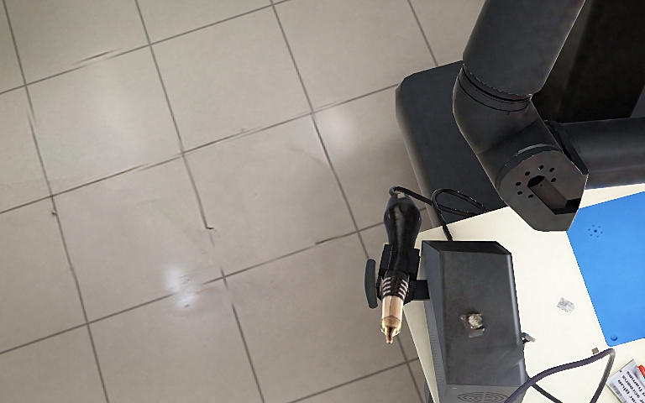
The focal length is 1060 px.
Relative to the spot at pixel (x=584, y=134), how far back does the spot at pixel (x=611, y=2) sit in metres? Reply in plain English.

Around 0.32 m deeper.

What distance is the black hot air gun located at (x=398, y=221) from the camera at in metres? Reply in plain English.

The camera is 1.30 m from the black hot air gun located at (x=398, y=221).

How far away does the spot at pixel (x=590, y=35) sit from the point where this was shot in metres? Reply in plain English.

That's 1.53 m.

